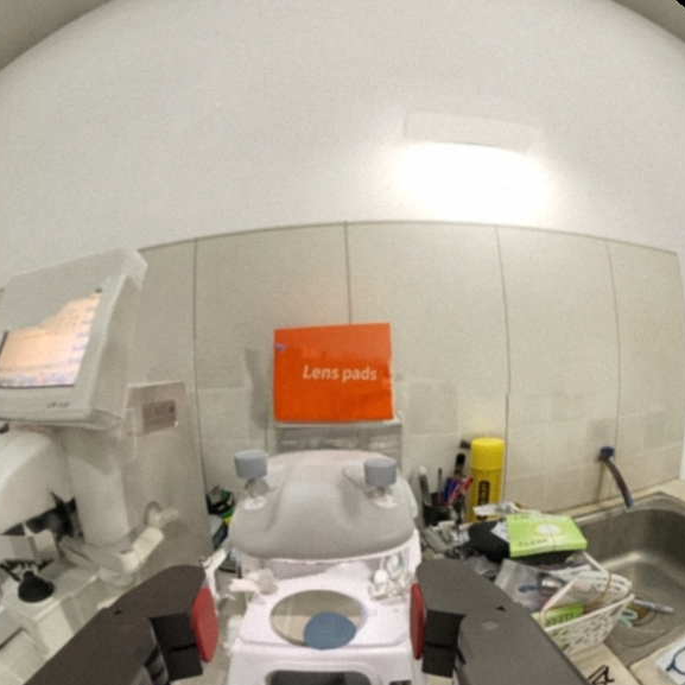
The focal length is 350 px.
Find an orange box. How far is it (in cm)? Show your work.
Position in the image: (337, 361)
Edge pixels: (273, 372), (392, 372)
Size in pixels = 392 − 273 = 119 px
Physical size ≈ 19.1 cm
Distance from the camera = focal length × physical size ÷ size in pixels = 350 × 19.1 ÷ 119 = 56.2 cm
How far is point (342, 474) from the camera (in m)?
0.30
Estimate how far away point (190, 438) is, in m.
0.41
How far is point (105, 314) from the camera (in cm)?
25.2
